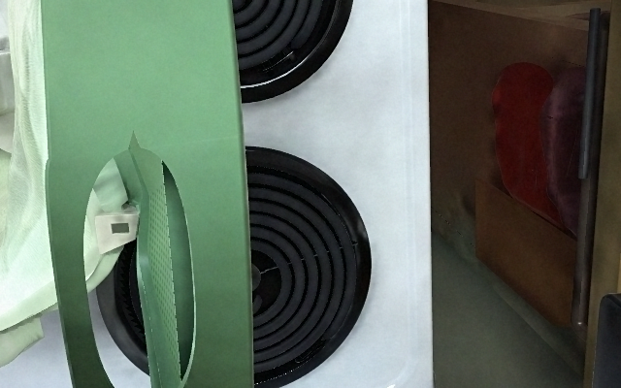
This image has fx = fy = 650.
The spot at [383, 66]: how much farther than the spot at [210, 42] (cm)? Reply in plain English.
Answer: The spot at [383, 66] is farther from the camera than the spot at [210, 42] by 45.1 cm.
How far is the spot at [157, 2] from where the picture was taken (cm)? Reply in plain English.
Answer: In camera coordinates, the spot at [157, 2] has a depth of 9.7 cm.
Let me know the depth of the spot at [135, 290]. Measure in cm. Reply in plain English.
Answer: The spot at [135, 290] is at a depth of 56.2 cm.
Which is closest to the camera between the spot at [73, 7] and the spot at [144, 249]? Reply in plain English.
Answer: Of the two, the spot at [73, 7] and the spot at [144, 249], the one nearest the camera is the spot at [73, 7].
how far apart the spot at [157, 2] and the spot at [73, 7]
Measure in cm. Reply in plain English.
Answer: The spot at [157, 2] and the spot at [73, 7] are 1.2 cm apart.
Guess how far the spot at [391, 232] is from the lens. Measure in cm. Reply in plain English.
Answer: The spot at [391, 232] lies at roughly 60.4 cm from the camera.
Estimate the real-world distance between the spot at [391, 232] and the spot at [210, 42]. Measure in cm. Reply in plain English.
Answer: The distance separating the spot at [391, 232] and the spot at [210, 42] is roughly 51.4 cm.
